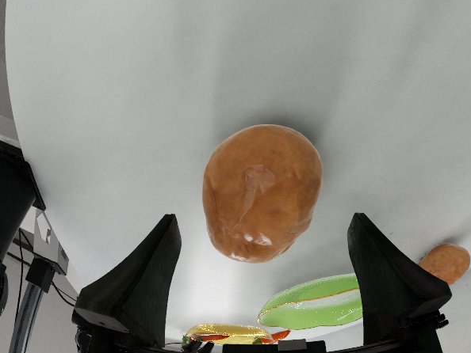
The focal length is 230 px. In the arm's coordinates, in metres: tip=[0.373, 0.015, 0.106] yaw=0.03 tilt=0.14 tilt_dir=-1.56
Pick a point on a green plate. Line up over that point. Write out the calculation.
Green plate: at (314, 309)
Spot straight below the gripper: (262, 176)
Gap right in the picture ≈ 0.115 m
Gap up in the picture ≈ -0.349 m
Picture right, in the arm's axes = (cos(yaw), sin(yaw)) = (cos(0.03), sin(0.03)) = (1.000, 0.030)
Picture up, in the arm's axes = (-sin(yaw), cos(yaw)) = (-0.030, 1.000)
Move = gap right · picture right + gap up · picture up = 0.115 · (1.000, 0.030) + (-0.349) · (-0.030, 1.000) = (0.125, -0.346) m
Goal = tip + move = (0.373, 0.015) + (0.125, -0.346) = (0.498, -0.331) m
Length of the move = √(0.125² + (-0.346)²) = 0.368 m
Lined up to begin with (within 0.02 m)? 0.368 ≥ 0.02, so no
